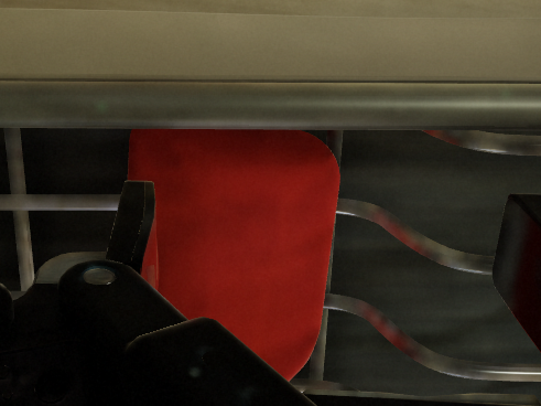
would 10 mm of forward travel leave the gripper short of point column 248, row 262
Yes.
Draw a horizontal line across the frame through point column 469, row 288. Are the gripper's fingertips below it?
No.
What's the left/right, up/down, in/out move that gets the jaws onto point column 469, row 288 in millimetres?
Right: 60 mm, down: 57 mm and forward: 62 mm.
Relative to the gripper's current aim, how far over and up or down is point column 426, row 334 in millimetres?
Right: 48 mm and down: 74 mm.
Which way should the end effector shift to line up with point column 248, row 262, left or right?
Left.
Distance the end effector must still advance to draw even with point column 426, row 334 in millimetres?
Roughly 61 mm.
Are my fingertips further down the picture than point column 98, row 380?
No.
